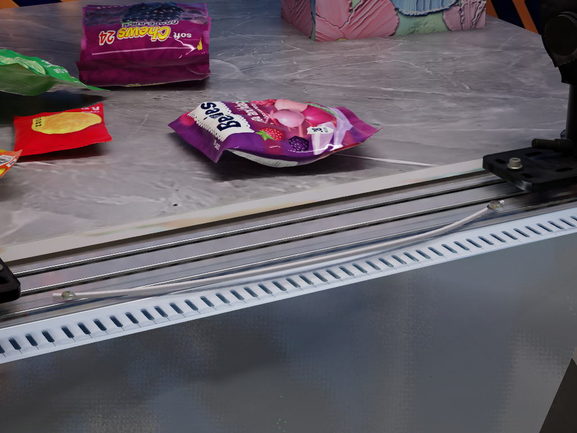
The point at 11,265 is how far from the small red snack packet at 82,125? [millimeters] 210
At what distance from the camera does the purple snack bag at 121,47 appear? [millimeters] 1330
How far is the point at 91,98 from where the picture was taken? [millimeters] 1330
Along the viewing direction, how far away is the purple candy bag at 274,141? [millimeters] 1127
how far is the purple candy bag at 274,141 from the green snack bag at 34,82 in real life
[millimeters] 255
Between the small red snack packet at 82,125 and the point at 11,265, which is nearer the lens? point at 11,265
